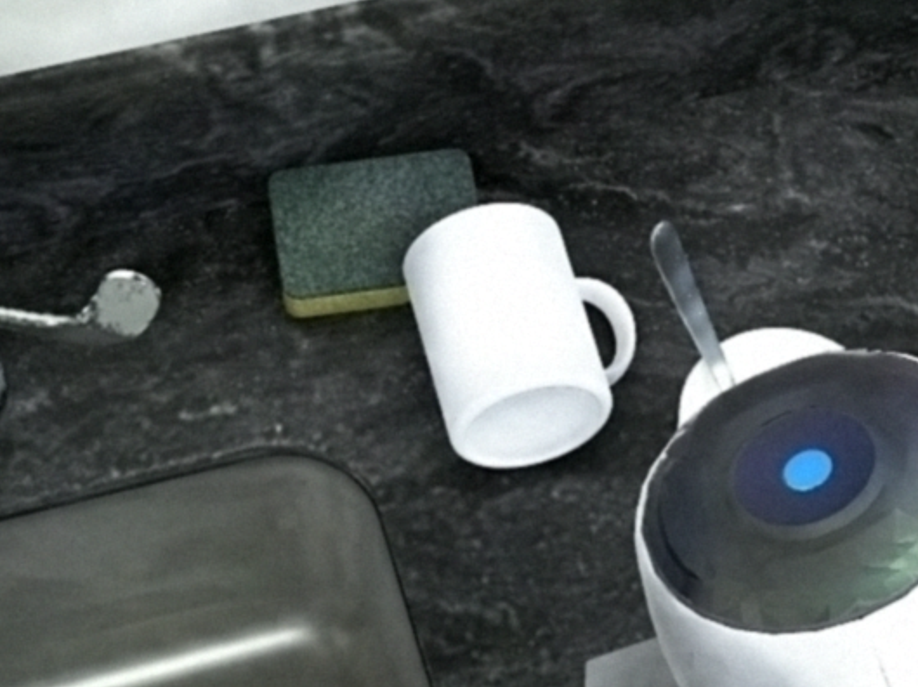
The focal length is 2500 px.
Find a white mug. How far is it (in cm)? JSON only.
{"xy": [511, 375], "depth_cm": 98.3}
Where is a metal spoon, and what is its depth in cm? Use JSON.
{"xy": [708, 349], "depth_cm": 95.5}
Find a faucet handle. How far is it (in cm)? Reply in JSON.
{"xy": [136, 300], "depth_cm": 96.2}
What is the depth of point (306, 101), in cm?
106.4
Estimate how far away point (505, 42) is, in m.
1.070
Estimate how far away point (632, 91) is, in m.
1.126
